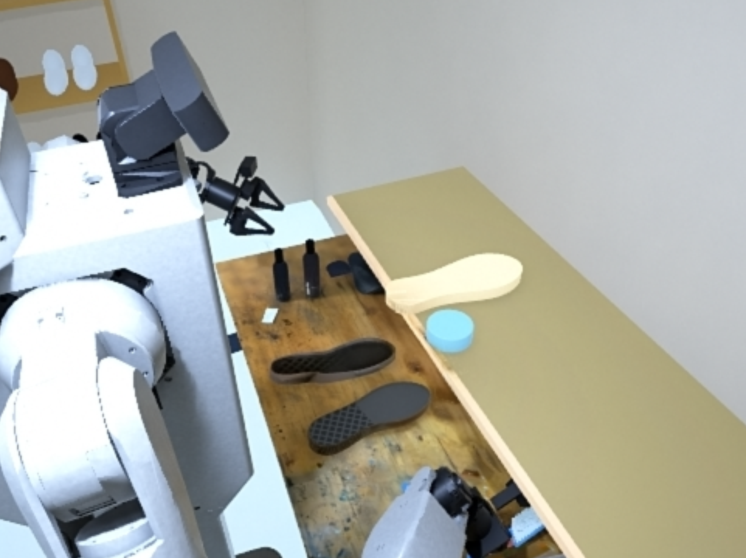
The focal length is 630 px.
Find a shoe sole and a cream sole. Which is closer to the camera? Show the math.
Shoe sole: pixel (393, 400), depth ≈ 130.1 cm
Cream sole: pixel (490, 279), depth ≈ 113.9 cm
Comparison: 113.9 < 130.1
Closer to the camera: cream sole
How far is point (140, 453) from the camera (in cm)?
49.3
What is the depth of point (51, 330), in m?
0.542
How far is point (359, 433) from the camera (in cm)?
123.5
